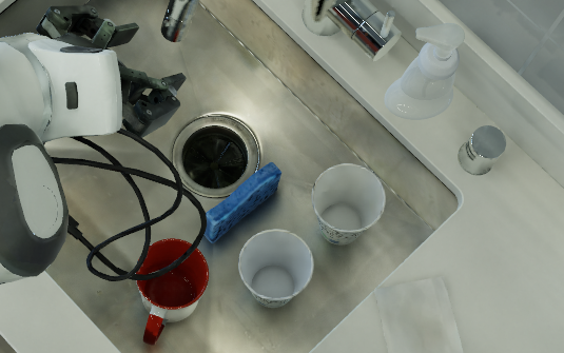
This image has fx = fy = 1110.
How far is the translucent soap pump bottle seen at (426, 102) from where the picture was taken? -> roughly 4.2 ft
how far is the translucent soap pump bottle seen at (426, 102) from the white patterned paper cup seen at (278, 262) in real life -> roughly 0.9 ft
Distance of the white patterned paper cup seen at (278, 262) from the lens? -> roughly 4.7 ft
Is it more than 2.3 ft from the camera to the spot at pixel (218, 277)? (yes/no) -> yes
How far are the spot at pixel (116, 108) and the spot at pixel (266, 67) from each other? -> roughly 2.2 ft
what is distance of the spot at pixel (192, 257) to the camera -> roughly 4.5 ft
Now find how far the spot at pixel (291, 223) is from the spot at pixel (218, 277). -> roughly 0.4 ft
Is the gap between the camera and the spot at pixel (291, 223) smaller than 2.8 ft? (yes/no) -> no
